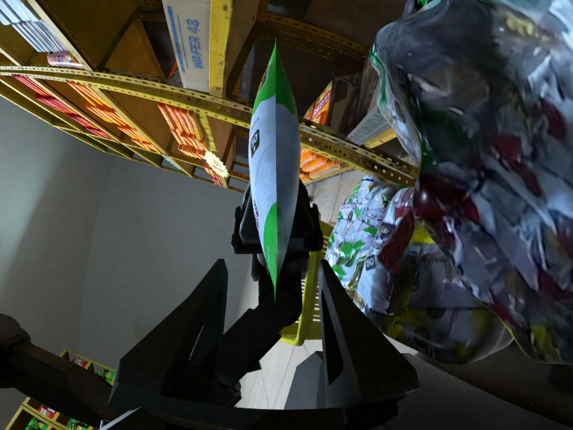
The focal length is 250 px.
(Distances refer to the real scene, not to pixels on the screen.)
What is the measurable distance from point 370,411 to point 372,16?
0.667 meters

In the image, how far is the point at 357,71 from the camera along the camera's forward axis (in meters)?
0.562

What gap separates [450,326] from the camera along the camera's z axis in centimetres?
21.1

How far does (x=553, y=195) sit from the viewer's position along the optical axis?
0.346 feet

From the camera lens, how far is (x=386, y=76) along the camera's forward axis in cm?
24.5

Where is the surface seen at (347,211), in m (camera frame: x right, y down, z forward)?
(0.137, -0.008, 0.558)

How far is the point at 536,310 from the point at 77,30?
826 millimetres

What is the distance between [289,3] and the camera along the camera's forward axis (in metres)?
0.495

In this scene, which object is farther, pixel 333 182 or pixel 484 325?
pixel 333 182

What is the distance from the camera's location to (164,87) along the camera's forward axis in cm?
46.7

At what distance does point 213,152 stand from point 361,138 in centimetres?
66.4

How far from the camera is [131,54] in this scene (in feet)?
2.056

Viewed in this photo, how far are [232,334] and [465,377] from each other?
0.395 metres

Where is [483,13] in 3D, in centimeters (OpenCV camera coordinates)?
(16.0, -16.4, 11.3)

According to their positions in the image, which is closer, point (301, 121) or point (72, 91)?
point (301, 121)

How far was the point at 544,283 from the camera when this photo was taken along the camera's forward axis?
117 mm

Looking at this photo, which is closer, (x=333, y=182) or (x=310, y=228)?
(x=310, y=228)
